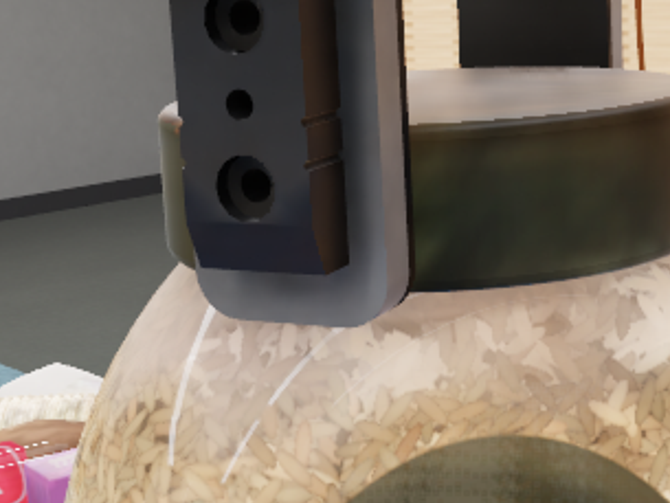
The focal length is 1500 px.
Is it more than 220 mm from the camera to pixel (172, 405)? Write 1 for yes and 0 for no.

0

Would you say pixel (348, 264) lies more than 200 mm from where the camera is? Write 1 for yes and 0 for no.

0

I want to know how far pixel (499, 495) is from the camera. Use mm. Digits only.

164

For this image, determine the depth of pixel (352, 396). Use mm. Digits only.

157

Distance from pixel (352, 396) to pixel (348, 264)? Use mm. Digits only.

18

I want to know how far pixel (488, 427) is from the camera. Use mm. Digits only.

163

